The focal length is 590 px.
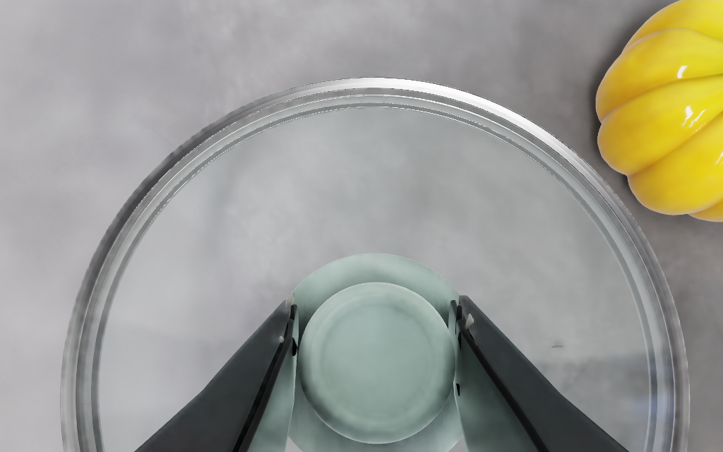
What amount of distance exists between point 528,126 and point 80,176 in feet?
0.58

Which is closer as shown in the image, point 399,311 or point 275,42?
point 399,311

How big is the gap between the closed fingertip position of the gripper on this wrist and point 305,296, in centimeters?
1.8

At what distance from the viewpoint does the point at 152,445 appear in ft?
0.28

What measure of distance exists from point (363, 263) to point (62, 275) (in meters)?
0.15

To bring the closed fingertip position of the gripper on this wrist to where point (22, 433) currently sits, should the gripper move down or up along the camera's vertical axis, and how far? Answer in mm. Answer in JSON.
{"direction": "down", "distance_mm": 55}

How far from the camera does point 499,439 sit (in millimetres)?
96

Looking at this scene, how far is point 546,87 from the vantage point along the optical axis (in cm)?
24.7

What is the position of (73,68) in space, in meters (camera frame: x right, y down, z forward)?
(-0.120, -0.066, 0.247)

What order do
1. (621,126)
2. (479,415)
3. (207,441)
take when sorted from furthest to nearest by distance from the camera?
(621,126), (479,415), (207,441)

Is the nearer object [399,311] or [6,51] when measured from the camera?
[399,311]

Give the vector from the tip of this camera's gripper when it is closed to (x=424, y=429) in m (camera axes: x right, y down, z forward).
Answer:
(0.011, 0.023, -0.002)

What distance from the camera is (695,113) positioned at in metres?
0.19

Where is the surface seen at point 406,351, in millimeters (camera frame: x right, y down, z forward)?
(8, 23, 110)

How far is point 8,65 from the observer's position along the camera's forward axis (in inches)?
9.71

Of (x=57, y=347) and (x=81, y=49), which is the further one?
(x=81, y=49)

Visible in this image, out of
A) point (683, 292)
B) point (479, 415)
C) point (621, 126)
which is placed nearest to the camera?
point (479, 415)

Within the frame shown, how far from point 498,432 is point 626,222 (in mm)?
85

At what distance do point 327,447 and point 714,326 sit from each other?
0.575 ft

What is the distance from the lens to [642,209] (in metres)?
0.24

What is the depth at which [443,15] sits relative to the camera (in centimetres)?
25.3

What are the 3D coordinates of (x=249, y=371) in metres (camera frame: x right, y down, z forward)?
(-0.019, 0.025, 0.101)

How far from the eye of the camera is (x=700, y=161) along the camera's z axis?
0.19 m

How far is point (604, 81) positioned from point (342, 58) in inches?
4.10

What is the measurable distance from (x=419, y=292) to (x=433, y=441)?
0.03m

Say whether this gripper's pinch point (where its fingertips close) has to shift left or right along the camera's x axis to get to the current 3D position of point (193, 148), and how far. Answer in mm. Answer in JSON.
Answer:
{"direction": "left", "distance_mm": 49}

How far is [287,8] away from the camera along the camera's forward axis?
0.25 m
